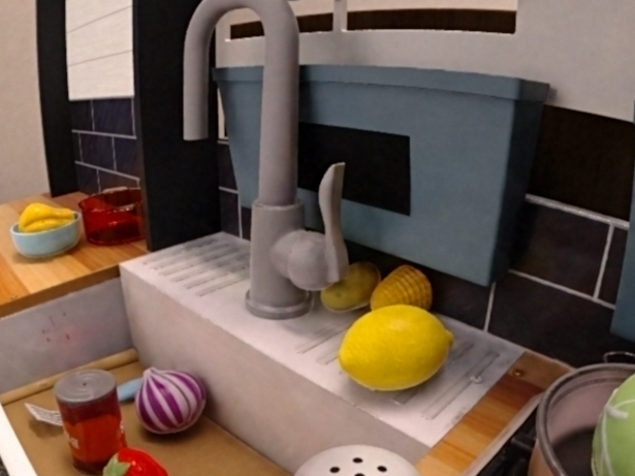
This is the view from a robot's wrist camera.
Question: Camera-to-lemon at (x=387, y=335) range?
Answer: 228 millimeters

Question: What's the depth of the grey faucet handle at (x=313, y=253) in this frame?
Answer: 292 millimeters

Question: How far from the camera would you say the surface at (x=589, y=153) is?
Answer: 355 millimeters

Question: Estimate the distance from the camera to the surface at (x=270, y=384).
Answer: 287 millimeters

